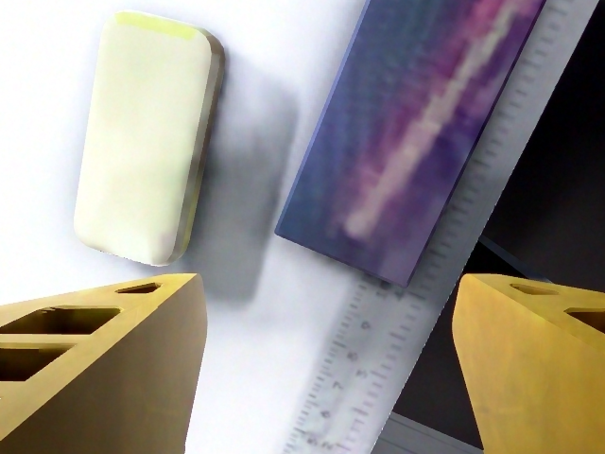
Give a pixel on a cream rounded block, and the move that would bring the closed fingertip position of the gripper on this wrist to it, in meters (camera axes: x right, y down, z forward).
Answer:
[168, 58], offset (-0.035, -0.052, 0.020)

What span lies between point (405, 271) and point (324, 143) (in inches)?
1.47

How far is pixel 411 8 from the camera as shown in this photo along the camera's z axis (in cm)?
9.9

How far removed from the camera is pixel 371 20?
0.329 ft

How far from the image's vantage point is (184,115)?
104 mm

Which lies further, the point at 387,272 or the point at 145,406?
the point at 387,272

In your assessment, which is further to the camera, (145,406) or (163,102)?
(163,102)

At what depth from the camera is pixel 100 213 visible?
11.1 cm

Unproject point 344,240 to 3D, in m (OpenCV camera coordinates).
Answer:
(0.010, 0.003, 0.110)

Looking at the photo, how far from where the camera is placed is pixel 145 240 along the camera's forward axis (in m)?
0.11

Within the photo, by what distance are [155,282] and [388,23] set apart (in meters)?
0.07

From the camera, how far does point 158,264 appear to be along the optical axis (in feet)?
0.37

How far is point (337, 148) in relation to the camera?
0.11 meters

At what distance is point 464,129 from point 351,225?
0.03 meters

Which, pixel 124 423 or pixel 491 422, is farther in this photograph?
pixel 491 422

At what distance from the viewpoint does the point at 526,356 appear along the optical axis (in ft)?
0.19

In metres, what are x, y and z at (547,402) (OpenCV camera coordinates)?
(0.030, 0.021, 0.054)

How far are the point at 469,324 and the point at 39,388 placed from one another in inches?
2.54
